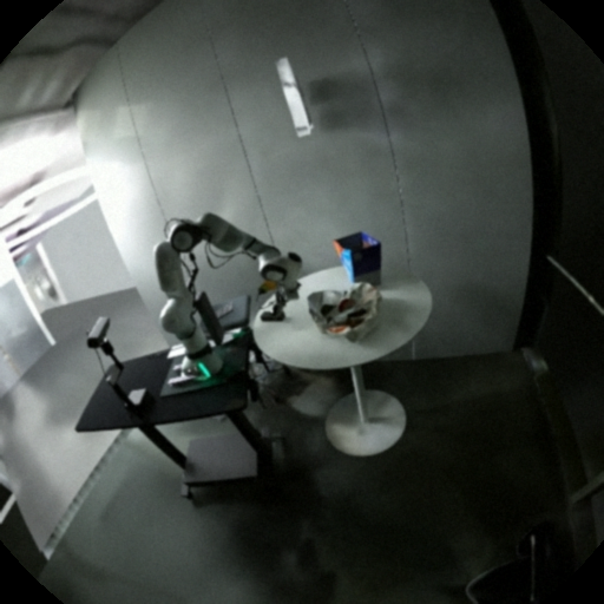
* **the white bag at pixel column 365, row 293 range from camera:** 1.19 metres
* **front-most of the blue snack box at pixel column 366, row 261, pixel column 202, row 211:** the blue snack box at pixel column 366, row 261
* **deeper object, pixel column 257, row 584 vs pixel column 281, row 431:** pixel column 281, row 431
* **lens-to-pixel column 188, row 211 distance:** 2.04 metres
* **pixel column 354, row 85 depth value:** 1.23 metres
